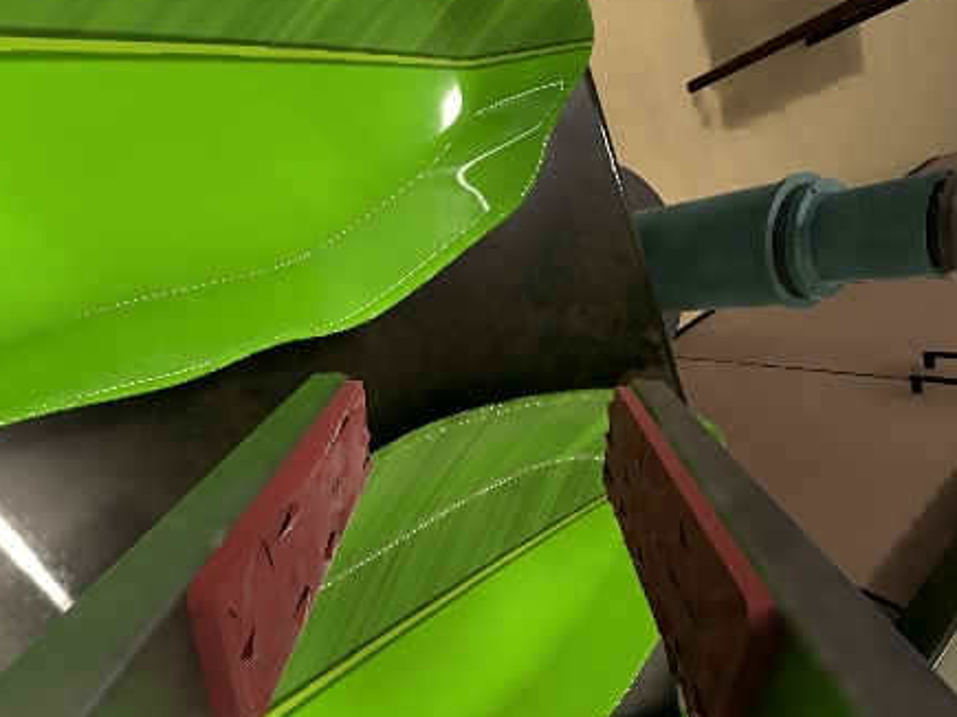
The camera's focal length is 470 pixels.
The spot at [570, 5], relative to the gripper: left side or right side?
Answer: right
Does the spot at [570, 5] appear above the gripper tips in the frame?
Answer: yes
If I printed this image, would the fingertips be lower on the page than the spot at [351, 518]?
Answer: no
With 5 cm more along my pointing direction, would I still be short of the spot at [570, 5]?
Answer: yes
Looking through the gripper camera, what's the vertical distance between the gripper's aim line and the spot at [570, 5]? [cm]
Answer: up 8.8 cm
